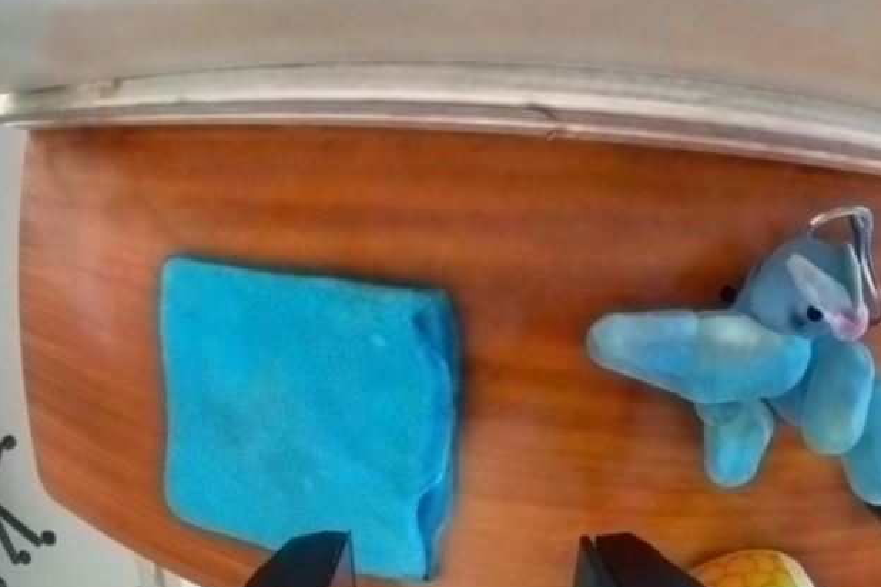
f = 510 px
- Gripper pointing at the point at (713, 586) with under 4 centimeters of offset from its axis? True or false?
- False
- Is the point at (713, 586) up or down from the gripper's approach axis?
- Down
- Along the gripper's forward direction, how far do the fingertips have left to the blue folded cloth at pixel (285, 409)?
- 5.7 centimeters
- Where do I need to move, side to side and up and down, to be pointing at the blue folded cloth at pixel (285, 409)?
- 5.7 centimeters left / 1.8 centimeters up
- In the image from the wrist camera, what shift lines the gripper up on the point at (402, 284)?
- 1.8 centimeters left / 6.1 centimeters up
